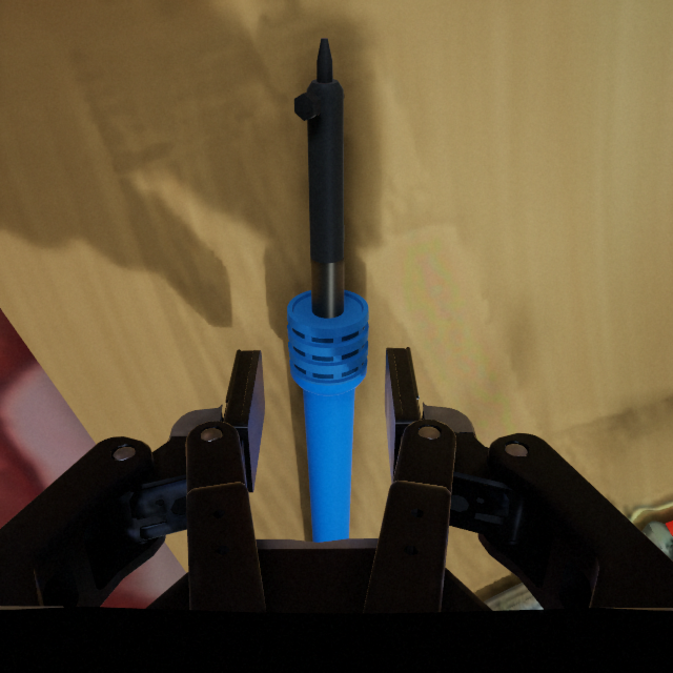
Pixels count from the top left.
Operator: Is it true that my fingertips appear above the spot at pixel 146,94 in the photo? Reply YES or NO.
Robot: NO
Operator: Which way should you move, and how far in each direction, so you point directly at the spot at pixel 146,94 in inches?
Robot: 1.9 to the left, 3.0 up
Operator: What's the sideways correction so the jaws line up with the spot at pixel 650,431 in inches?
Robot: 4.4 to the right
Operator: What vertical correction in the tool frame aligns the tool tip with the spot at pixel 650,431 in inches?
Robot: 1.4 down
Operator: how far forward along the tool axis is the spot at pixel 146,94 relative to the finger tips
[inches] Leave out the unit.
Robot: 0.9
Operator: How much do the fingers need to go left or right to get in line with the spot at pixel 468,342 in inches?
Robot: 1.8 to the right
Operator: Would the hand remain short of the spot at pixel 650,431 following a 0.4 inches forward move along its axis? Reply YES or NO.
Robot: YES
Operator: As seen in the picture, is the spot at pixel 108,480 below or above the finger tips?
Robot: below
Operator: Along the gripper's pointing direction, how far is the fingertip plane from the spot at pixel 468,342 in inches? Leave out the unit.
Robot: 0.9
